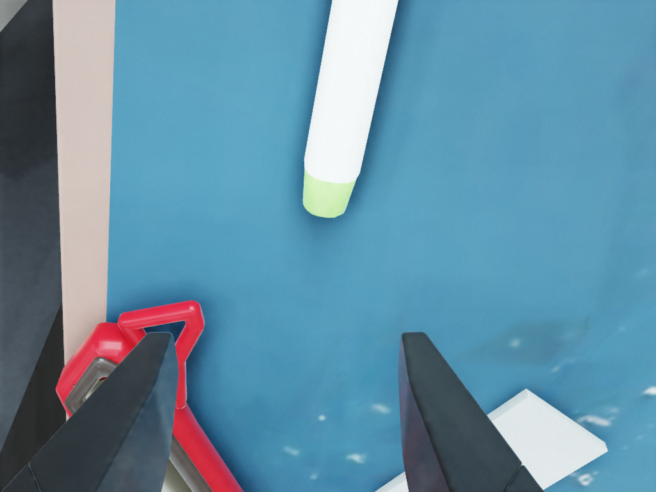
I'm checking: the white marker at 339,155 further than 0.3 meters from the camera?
no

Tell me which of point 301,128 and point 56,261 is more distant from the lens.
point 56,261

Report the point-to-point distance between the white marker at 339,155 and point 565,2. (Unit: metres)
0.051 meters

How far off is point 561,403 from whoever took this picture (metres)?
0.214 meters

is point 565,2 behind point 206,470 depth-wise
no

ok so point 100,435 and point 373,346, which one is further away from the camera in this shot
point 373,346

